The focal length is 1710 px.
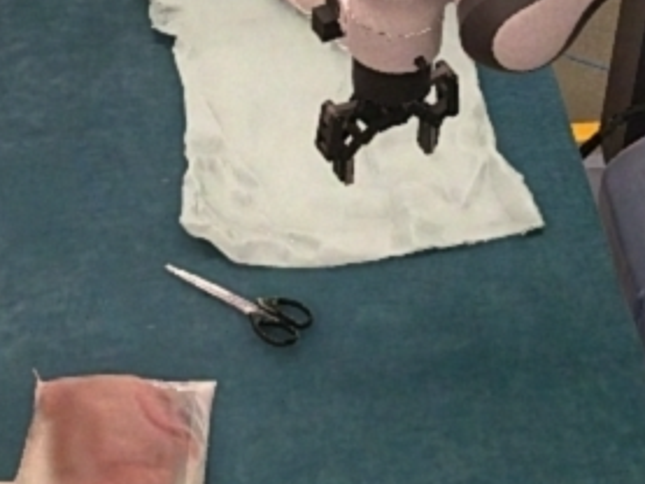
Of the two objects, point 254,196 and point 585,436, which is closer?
point 585,436

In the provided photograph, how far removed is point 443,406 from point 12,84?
2.248ft

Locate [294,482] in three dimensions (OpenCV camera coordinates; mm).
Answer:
(-27, 233, 1680)

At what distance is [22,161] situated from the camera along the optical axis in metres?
1.969

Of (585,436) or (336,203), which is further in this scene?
(336,203)

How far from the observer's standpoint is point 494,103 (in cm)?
204.3

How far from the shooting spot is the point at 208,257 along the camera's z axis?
6.148 ft

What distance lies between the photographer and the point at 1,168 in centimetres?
196.1

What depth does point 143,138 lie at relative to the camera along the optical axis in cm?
199.7

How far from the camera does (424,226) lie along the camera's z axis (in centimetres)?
188.3

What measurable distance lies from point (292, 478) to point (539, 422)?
10.04 inches

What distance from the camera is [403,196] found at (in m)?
1.909

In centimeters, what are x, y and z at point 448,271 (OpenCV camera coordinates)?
(13.6, 3.1, 186.5)

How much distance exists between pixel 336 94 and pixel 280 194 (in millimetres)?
175

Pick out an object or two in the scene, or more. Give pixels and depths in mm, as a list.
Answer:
- black handled scissors (261, 317): 1800 mm

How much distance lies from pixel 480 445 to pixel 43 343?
464mm

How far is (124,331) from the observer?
1.803 meters
